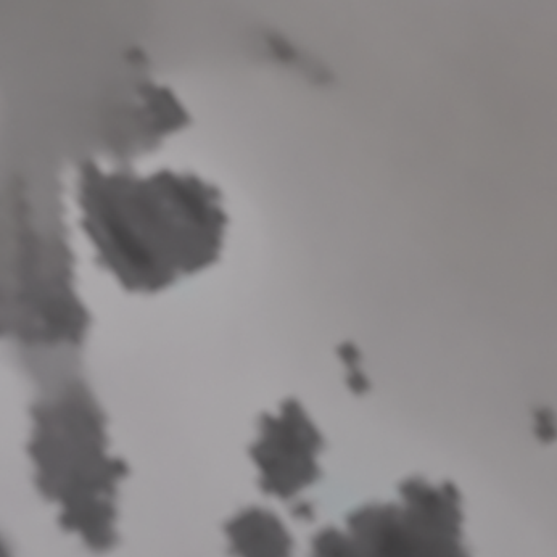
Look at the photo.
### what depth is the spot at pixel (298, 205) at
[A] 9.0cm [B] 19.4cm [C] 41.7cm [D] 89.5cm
B

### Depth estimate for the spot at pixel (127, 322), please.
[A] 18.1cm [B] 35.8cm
A

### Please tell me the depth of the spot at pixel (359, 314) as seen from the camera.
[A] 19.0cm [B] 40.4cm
A

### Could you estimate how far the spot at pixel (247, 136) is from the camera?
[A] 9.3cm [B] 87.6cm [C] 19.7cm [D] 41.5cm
C

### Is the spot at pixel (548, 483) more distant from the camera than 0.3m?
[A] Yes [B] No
B

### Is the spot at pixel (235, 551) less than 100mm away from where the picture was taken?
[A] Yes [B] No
B

